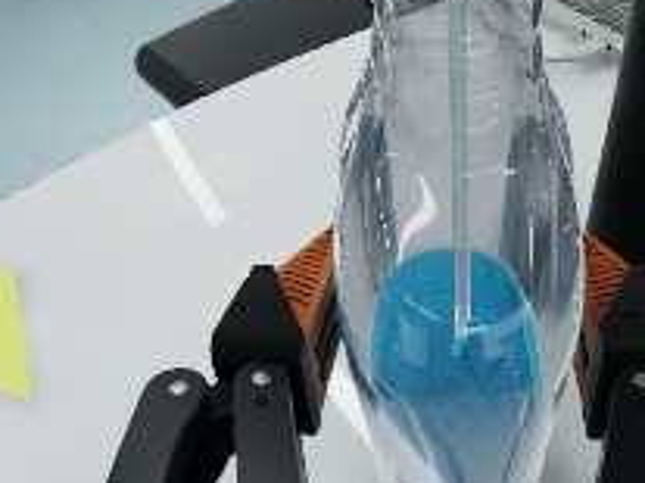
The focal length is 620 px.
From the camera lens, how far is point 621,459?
0.102 m

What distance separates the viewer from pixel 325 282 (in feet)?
0.541

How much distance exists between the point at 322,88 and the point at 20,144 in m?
1.749

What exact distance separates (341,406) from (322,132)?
0.619ft

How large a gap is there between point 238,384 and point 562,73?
360 millimetres

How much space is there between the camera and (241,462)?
0.378 ft

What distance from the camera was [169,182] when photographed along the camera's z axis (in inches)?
14.92

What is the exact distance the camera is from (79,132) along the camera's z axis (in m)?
1.843

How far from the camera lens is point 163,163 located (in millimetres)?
392

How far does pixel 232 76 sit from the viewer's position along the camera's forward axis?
0.988 meters

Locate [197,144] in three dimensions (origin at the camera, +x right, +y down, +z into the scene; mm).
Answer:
(-83, -61, 400)

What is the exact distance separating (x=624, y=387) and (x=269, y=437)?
7.4 centimetres

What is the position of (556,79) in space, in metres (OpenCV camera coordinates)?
(0.159, -0.113, 0.400)

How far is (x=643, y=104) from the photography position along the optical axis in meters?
0.165
